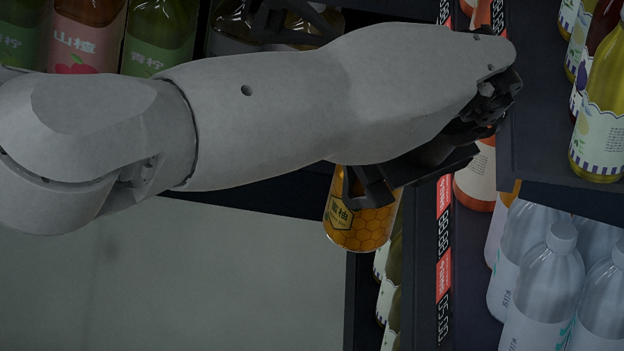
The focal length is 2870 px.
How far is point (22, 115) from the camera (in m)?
2.16
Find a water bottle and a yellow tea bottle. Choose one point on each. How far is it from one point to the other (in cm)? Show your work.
Water bottle: pixel (543, 291), depth ≈ 285.5 cm
Yellow tea bottle: pixel (619, 99), depth ≈ 266.6 cm
Offset across the image ≈ 19.8 cm
Depth offset = 285.5 - 266.6 = 18.9 cm
Distance = √(offset across the image² + depth offset²) = √(19.8² + 18.9²) = 27.4 cm
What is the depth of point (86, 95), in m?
2.19
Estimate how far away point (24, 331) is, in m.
3.91
